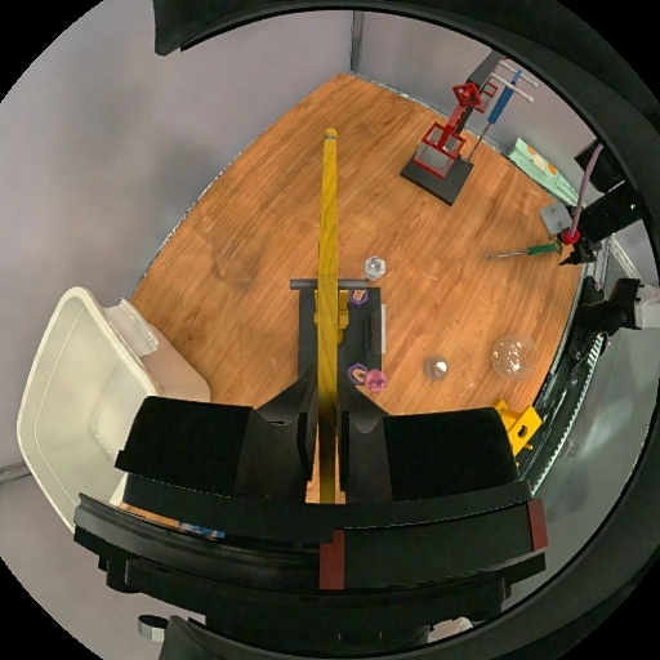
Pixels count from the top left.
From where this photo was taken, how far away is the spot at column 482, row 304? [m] It's roughly 0.410 m from the lens.
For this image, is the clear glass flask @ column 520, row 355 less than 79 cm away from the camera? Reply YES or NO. YES.
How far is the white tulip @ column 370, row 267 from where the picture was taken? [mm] 250 mm or so.
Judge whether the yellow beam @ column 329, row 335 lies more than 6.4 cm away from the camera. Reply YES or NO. YES.
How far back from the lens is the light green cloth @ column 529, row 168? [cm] I'd estimate 43.5 cm.
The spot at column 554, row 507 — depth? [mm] The camera is 363 mm from the spot at column 554, row 507.
